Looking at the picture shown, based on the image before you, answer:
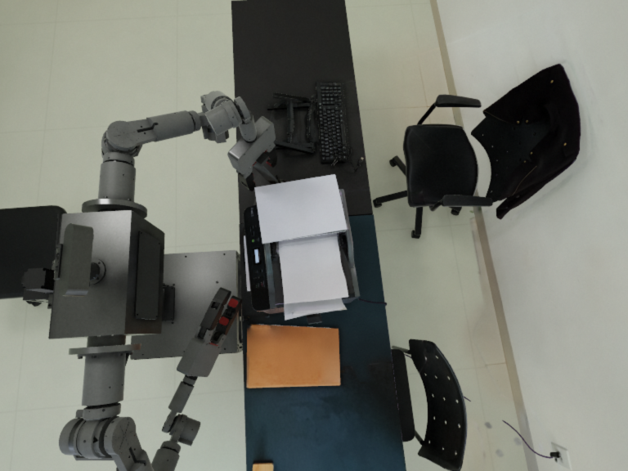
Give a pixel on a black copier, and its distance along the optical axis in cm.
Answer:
[266,260], 134.0 cm

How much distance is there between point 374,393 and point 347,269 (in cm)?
55.6

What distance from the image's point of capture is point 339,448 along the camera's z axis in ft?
4.787

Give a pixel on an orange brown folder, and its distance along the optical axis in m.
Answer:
(284,353), 1.527 m

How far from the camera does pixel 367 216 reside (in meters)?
1.693

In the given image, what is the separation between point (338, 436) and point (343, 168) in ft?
3.661

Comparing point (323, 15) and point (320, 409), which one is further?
point (323, 15)

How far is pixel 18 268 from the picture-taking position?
6.139 ft

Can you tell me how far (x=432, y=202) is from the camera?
1948mm

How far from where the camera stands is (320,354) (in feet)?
5.014

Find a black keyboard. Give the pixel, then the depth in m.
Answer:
(338, 130), 1.775 m

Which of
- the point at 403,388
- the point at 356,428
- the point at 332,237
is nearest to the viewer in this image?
the point at 332,237

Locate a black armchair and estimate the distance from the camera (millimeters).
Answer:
(440, 165), 2001 millimeters

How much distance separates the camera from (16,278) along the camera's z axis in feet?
6.100

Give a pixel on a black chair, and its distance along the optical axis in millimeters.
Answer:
(456, 417), 1433 millimeters

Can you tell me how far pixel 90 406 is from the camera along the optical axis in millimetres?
946

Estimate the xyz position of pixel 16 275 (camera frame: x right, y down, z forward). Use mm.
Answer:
(-1437, 192, 1863)

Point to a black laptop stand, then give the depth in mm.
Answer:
(299, 148), 1709 mm

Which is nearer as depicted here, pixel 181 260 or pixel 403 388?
pixel 403 388

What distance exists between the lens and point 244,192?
1713mm

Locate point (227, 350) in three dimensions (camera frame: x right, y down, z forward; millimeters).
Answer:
(-420, 562, 1870)

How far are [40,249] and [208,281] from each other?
83.1 centimetres

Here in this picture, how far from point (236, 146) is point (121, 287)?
533 millimetres
